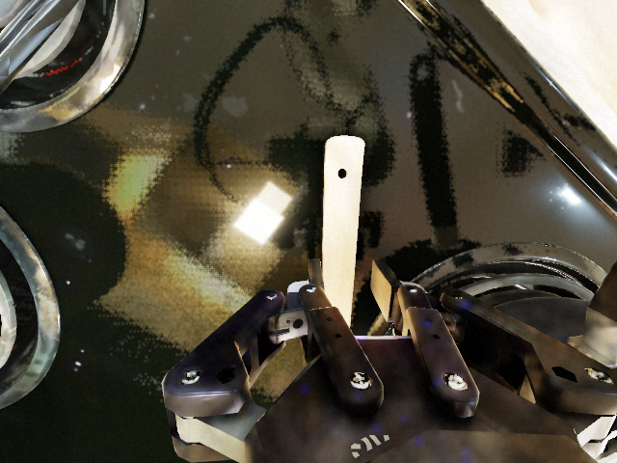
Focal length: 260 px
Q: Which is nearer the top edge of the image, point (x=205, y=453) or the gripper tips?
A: The gripper tips
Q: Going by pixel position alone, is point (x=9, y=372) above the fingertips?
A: No
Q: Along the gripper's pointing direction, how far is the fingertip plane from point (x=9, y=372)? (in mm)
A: 27 mm
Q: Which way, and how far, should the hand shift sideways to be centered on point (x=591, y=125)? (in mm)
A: Right: 157 mm
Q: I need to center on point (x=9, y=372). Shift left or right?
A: Left
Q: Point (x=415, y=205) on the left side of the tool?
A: No
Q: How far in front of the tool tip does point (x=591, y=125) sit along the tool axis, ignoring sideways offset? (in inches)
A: 0.7 in
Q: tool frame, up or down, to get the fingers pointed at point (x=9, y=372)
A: Down
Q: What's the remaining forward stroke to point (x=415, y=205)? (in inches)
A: 0.9 in
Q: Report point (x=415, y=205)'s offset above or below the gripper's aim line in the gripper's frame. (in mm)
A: Up: 40 mm
